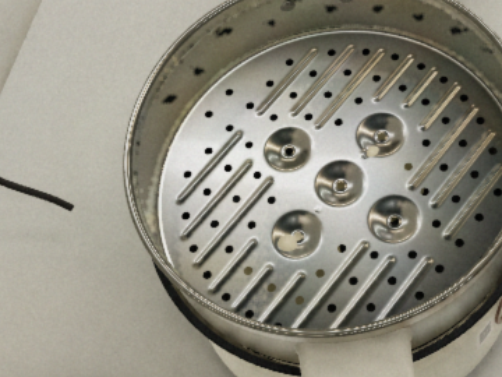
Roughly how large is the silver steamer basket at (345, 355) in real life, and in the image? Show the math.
Real size ≈ 29.9 cm
Opposite edges: (203, 318), (479, 16)
Apparent size = sqrt((479 - 203)^2 + (318 - 16)^2) = 409 px
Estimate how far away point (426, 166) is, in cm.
88.3
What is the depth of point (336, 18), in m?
0.945
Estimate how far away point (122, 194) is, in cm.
105.4
